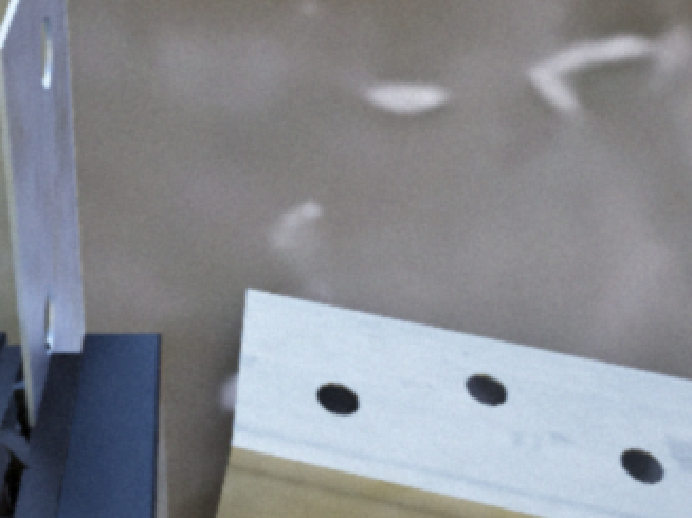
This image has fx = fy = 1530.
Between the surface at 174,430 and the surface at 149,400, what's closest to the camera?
the surface at 149,400
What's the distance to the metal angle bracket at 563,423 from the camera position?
8.1 in
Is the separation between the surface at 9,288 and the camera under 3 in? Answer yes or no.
no
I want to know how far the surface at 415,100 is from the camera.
8.8 in
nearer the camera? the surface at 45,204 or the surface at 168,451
the surface at 45,204
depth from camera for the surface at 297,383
7.9 in
